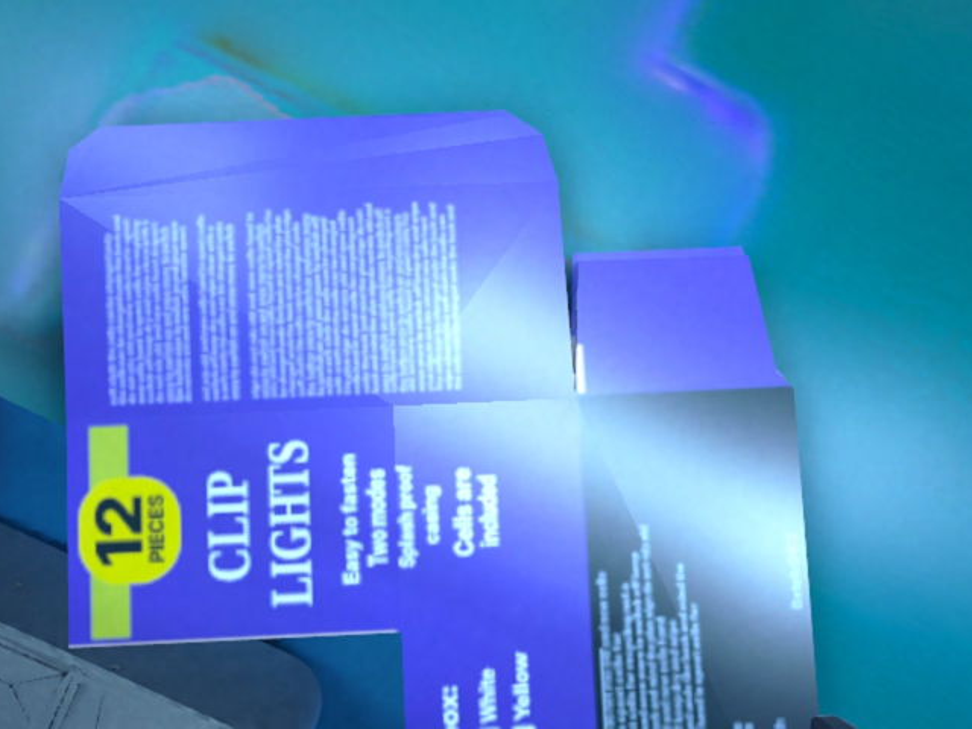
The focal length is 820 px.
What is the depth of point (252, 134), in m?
0.15
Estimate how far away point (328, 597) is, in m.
0.15
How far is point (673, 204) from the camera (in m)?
0.16
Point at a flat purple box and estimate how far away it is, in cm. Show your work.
Position in the image: (482, 471)
Edges: (67, 431), (795, 416)
Apparent size = √((795 − 67)² + (431 − 416)²) = 728 px
Real size ≈ 13.6 cm
Distance = focal length × real size ÷ apparent size = 820 × 13.6 ÷ 728 = 15.3 cm
